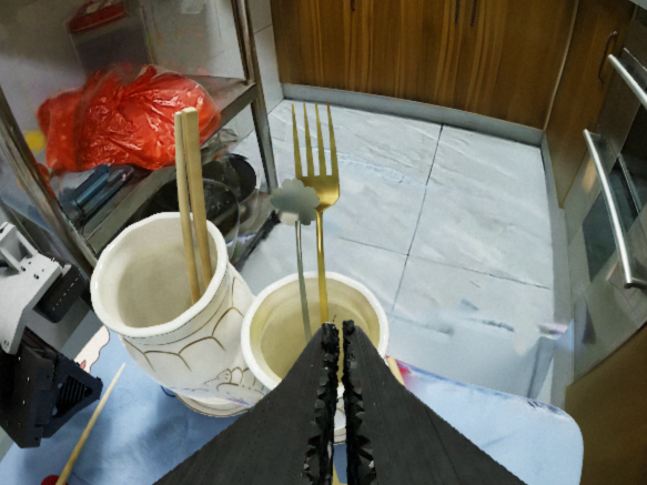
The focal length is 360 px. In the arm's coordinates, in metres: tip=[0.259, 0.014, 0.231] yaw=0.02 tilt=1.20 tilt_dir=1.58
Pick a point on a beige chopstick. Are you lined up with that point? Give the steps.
Beige chopstick: pixel (77, 448)
Going straight down, the gripper lands at: (338, 447)
Error right in the image ≈ -0.232 m
Error up in the image ≈ -0.040 m
Image right, in the arm's axes = (cos(yaw), sin(yaw)) = (cos(0.02), sin(0.02)) = (1.000, 0.020)
Image up, in the arm's axes = (-sin(yaw), cos(yaw)) = (-0.020, 1.000)
Move = error right · image right + error up · image up = -0.232 · (1.000, 0.020) + (-0.040) · (-0.020, 1.000) = (-0.231, -0.045) m
New position = tip + move = (0.259, 0.014) + (-0.231, -0.045) = (0.028, -0.031) m
Length of the move = √((-0.231)² + (-0.045)²) = 0.235 m
Lined up (within 0.02 m)? 0.235 ≥ 0.02, so no
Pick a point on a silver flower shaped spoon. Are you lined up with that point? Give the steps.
Silver flower shaped spoon: pixel (302, 205)
Going straight down, the gripper lands at: (338, 447)
Error right in the image ≈ -0.021 m
Error up in the image ≈ 0.110 m
Image right, in the arm's axes = (cos(yaw), sin(yaw)) = (cos(0.02), sin(0.02)) = (1.000, 0.020)
Image up, in the arm's axes = (-sin(yaw), cos(yaw)) = (-0.020, 1.000)
Move = error right · image right + error up · image up = -0.021 · (1.000, 0.020) + 0.110 · (-0.020, 1.000) = (-0.023, 0.110) m
New position = tip + move = (0.259, 0.014) + (-0.023, 0.110) = (0.236, 0.124) m
Length of the move = √((-0.023)² + 0.110²) = 0.112 m
Lined up (within 0.02 m)? 0.112 ≥ 0.02, so no
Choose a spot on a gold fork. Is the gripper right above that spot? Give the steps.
Gold fork: pixel (332, 194)
Going straight down, the gripper lands at: (338, 447)
Error right in the image ≈ -0.003 m
Error up in the image ≈ 0.116 m
Image right, in the arm's axes = (cos(yaw), sin(yaw)) = (cos(0.02), sin(0.02)) = (1.000, 0.020)
Image up, in the arm's axes = (-sin(yaw), cos(yaw)) = (-0.020, 1.000)
Move = error right · image right + error up · image up = -0.003 · (1.000, 0.020) + 0.116 · (-0.020, 1.000) = (-0.005, 0.116) m
New position = tip + move = (0.259, 0.014) + (-0.005, 0.116) = (0.254, 0.130) m
Length of the move = √((-0.005)² + 0.116²) = 0.116 m
Lined up (within 0.02 m)? 0.116 ≥ 0.02, so no
